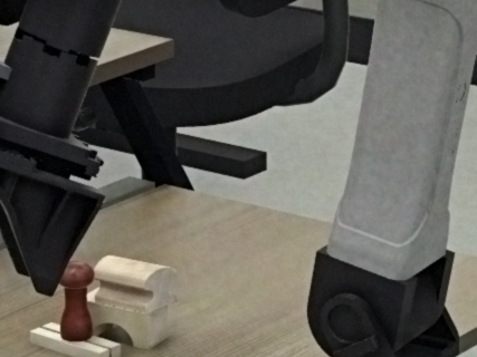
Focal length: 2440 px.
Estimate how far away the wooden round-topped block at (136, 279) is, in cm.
184.2
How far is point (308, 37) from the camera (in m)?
3.531
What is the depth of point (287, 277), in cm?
191.4
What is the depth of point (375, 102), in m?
1.437
